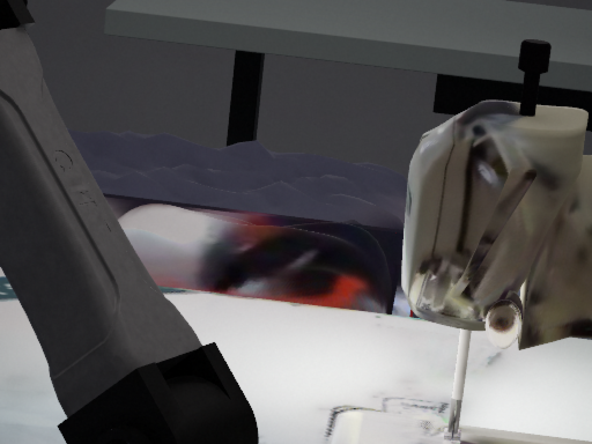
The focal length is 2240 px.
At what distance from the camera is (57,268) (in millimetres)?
1114

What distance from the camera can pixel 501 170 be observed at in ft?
4.473

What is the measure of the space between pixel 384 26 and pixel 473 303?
74.26 inches

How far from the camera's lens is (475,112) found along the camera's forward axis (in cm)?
139.8

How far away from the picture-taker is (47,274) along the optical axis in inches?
44.02

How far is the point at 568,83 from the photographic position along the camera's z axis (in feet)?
10.168

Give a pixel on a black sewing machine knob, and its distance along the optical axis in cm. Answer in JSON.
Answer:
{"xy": [532, 53], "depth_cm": 139.6}

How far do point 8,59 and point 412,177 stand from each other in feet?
1.114

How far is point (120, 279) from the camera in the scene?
1.116 m

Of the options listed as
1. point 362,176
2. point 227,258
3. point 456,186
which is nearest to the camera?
point 456,186

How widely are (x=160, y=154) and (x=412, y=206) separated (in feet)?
3.864

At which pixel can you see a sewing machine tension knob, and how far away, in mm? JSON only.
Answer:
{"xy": [507, 328], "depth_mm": 1351}

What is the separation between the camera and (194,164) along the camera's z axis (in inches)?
99.73

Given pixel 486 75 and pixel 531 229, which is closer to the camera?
pixel 531 229

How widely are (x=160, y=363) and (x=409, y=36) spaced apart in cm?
209.6

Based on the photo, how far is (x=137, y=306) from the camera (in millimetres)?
1113

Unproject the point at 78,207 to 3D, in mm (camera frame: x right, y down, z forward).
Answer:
(-109, -7, 1121)

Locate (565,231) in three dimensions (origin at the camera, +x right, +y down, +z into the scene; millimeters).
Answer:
(166, 6, 1382)
